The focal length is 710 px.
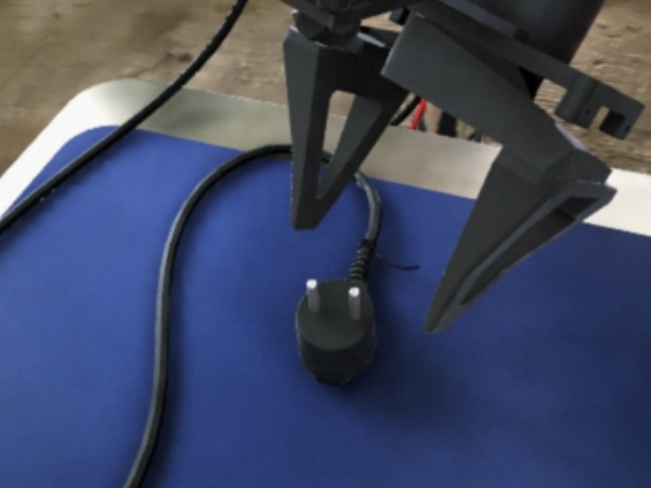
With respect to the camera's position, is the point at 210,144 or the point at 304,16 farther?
the point at 210,144

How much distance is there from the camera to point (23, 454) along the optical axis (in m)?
0.275

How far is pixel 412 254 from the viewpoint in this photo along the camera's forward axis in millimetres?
332

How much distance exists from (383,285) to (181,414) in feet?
0.343

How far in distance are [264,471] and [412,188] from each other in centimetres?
16.2

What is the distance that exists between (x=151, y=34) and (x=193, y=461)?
0.588 metres

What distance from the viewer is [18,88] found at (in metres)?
0.707

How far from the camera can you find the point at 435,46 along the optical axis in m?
0.221

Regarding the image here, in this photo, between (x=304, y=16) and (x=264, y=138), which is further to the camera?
(x=264, y=138)

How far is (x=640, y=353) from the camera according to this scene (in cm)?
29.1

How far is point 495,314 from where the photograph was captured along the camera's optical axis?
307 millimetres

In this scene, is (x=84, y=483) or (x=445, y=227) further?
(x=445, y=227)

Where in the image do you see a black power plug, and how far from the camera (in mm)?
(327, 312), 276 mm

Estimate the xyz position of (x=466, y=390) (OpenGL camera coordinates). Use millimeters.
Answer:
(56, -59, -284)

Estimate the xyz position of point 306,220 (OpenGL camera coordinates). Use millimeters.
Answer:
(-8, 10, -293)

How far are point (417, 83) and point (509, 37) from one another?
32 mm

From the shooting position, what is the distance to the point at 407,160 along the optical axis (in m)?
0.374

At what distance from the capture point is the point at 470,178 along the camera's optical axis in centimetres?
36.3
